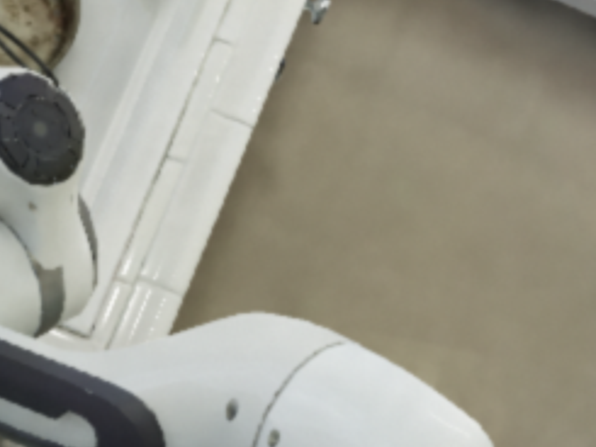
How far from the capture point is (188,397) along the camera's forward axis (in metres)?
1.026

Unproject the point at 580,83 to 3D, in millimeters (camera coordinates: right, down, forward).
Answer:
(394, -195, 2636)

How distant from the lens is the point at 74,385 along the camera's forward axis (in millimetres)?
1035

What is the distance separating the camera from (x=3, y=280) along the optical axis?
3.737 feet

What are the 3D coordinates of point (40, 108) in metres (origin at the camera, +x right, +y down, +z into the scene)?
(-0.155, -0.069, 1.128)

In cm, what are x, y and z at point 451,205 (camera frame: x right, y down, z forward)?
(20.8, -2.5, 255.8)

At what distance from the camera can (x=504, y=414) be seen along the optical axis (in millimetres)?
2505

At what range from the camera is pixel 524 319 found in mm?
2541

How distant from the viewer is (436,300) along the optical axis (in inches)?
99.35

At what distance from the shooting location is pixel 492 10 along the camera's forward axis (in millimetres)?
2636

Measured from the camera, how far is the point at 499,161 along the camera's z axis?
2.586 m

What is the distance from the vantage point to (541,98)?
2.619 metres
